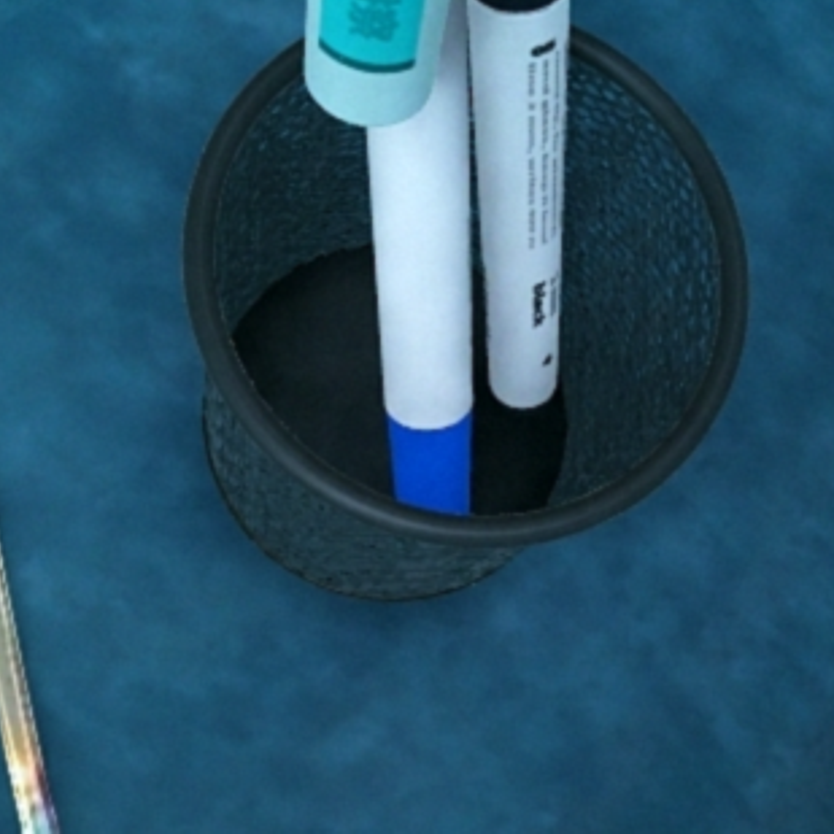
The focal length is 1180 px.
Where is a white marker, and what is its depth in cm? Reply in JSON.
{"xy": [522, 168], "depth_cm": 19.7}
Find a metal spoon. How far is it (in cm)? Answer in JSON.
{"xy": [33, 808], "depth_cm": 22.4}
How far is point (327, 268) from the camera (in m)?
0.272
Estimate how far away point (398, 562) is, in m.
0.206
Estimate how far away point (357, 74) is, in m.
0.141
